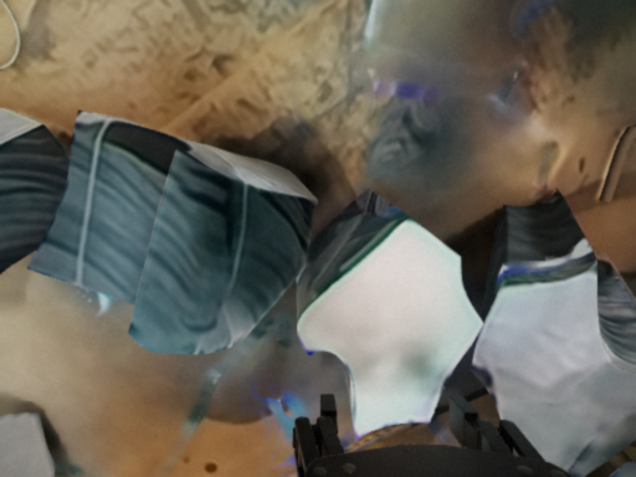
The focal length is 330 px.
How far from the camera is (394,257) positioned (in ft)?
0.589

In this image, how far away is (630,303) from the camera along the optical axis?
0.221 metres

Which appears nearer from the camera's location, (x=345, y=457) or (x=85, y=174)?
(x=345, y=457)

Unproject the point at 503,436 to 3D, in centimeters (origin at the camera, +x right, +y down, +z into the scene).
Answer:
(8.5, 9.1, 15.1)

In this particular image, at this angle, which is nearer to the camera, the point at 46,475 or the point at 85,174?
the point at 85,174

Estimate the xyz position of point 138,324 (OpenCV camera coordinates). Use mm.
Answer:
(-97, 47, 178)

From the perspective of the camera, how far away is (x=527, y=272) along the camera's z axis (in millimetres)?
199

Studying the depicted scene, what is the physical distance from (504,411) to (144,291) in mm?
235

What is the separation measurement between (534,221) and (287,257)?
0.188 m

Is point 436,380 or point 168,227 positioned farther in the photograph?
point 436,380

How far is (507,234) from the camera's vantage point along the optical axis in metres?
0.236

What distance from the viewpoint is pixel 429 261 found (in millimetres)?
181

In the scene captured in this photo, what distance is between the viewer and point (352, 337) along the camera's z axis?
198 millimetres

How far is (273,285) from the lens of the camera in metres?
0.235

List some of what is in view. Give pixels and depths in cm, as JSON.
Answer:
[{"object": "bent cable", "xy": [614, 174], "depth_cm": 25.7}]

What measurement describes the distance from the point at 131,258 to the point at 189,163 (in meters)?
0.074

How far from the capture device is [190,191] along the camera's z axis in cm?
16.5

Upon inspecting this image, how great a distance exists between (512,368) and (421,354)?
0.208 feet
